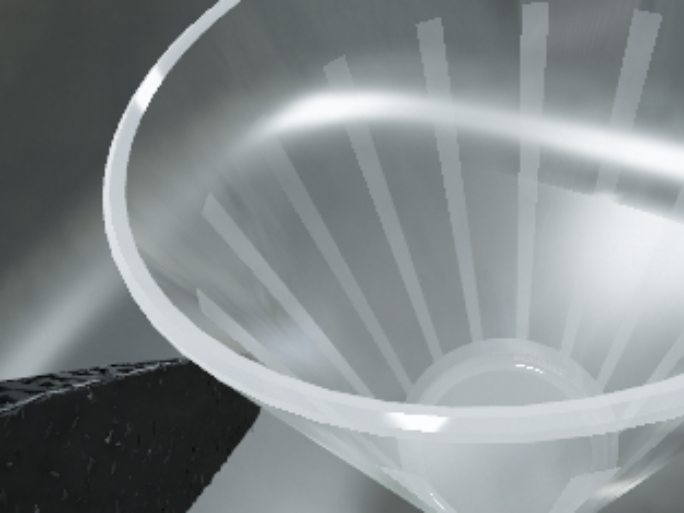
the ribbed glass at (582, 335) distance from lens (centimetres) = 14.2
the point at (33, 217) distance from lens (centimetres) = 24.1
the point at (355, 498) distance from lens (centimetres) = 15.5
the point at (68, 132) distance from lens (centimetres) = 24.5
